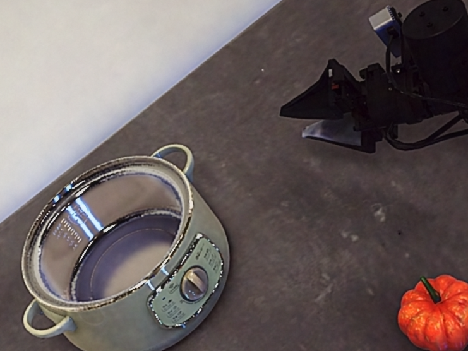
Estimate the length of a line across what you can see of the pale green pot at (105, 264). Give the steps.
Physical size ≈ 24.6 cm
Edge pixels: (34, 298), (219, 220)
Apparent size = √((219 - 34)² + (298 - 220)²) = 201 px
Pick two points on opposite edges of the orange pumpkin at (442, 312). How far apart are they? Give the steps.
Physical size ≈ 7.8 cm
Edge pixels: (428, 350), (455, 279)
Apparent size = √((455 - 428)² + (350 - 279)²) = 76 px
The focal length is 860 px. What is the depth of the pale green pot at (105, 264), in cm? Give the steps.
Distance from the camera = focal length × physical size / apparent size = 860 × 24.6 / 201 = 105.3 cm
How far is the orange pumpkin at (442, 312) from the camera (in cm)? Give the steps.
Distance from the camera = focal length × physical size / apparent size = 860 × 7.8 / 76 = 88.3 cm
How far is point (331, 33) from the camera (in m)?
1.283
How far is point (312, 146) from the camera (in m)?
1.165
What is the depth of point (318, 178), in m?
1.126
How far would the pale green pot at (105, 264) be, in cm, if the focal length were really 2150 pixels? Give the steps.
Distance from the camera = focal length × physical size / apparent size = 2150 × 24.6 / 201 = 263.1 cm
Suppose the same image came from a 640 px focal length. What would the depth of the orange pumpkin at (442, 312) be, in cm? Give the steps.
Distance from the camera = focal length × physical size / apparent size = 640 × 7.8 / 76 = 65.7 cm
